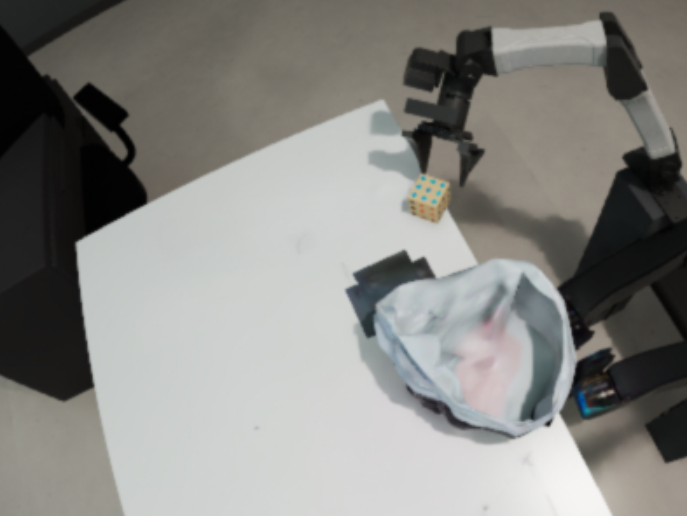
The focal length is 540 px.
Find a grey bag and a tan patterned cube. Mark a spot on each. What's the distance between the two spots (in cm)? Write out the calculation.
Grey bag: at (450, 347), depth ≈ 88.3 cm
Tan patterned cube: at (422, 203), depth ≈ 95.1 cm
Offset in the image plane ≈ 25.1 cm
Depth offset = 95.1 - 88.3 = 6.8 cm
Distance = sqrt(offset in the image plane^2 + depth offset^2) = sqrt(25.1^2 + 6.8^2) = 26.0 cm
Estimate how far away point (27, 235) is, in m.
1.15
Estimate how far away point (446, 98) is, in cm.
87.5
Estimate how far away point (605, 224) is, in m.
1.28
